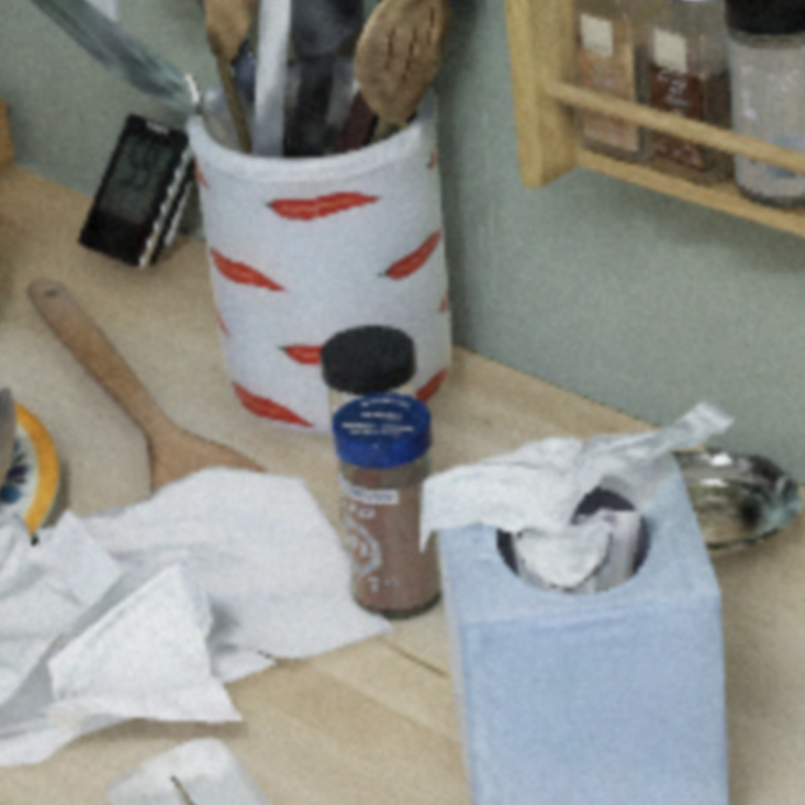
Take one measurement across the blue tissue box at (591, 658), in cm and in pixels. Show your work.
True span ≈ 11.8 cm
Edge pixels: (451, 674), (723, 643)
Span in pixels = √((723 - 451)² + (674 - 643)²) = 274 px
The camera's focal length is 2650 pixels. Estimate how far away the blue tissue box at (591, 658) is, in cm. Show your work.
Distance = focal length · true span / span in pixels = 2650 · 11.8 / 274 = 114.1 cm
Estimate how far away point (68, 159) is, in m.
1.83
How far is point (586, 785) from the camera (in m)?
1.16
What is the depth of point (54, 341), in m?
1.64
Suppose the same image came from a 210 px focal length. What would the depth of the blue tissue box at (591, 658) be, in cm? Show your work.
Distance = focal length · true span / span in pixels = 210 · 11.8 / 274 = 9.0 cm
